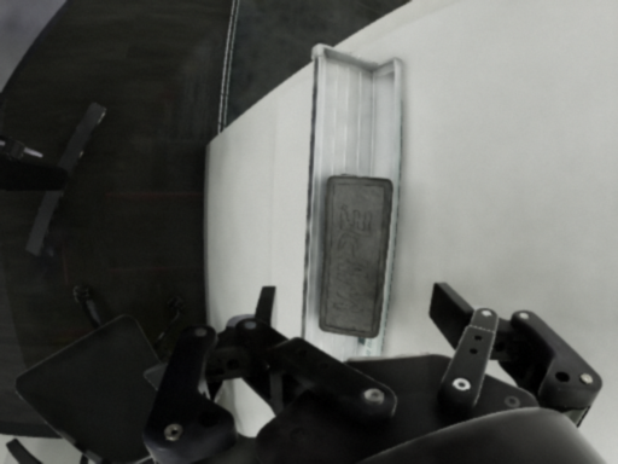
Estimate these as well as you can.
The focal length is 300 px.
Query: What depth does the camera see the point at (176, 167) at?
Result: Looks like 1178 mm.
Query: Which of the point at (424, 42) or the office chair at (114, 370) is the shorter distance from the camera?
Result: The point at (424, 42) sits closer.
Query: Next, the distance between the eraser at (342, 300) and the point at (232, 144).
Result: My estimate is 699 mm.
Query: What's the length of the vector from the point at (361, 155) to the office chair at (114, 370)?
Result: ~910 mm
